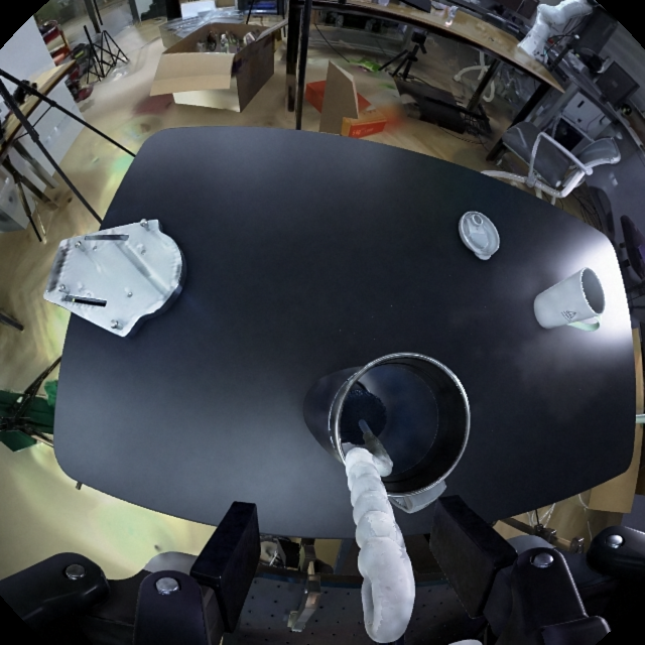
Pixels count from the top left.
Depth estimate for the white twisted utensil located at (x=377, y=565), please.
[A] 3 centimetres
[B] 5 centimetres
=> B
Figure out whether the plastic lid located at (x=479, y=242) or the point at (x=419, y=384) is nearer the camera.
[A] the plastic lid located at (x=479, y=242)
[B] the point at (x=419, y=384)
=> B
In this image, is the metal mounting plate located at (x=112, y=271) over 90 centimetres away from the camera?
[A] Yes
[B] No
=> B
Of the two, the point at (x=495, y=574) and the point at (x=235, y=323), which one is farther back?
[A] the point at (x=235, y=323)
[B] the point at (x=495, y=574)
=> A
